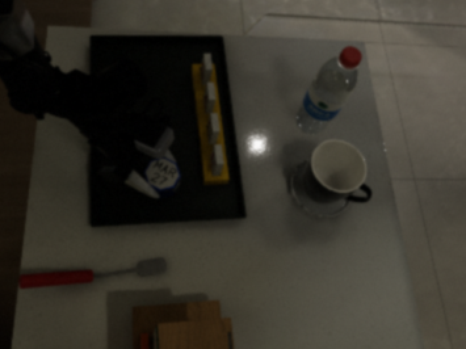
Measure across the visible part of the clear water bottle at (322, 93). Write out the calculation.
True span ≈ 6.2 cm
Edges: (309, 85), (342, 106)
Span in the image = √((342 - 309)² + (106 - 85)²) = 39 px
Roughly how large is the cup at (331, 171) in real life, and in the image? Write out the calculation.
True span ≈ 9.7 cm
Edges: (303, 172), (366, 170)
Span in the image = √((366 - 303)² + (172 - 170)²) = 63 px
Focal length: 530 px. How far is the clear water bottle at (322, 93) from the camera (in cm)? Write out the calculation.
Depth = focal length × true span / span in the image = 530 × 6.2 / 39 = 84.3 cm
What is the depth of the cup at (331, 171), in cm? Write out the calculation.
Depth = focal length × true span / span in the image = 530 × 9.7 / 63 = 81.6 cm
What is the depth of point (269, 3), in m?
2.181
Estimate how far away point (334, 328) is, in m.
0.808
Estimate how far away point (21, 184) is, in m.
1.700
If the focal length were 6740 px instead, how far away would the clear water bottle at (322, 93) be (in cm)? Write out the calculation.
Depth = focal length × true span / span in the image = 6740 × 6.2 / 39 = 1071.5 cm
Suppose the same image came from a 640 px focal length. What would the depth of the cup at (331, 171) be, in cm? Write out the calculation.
Depth = focal length × true span / span in the image = 640 × 9.7 / 63 = 98.5 cm
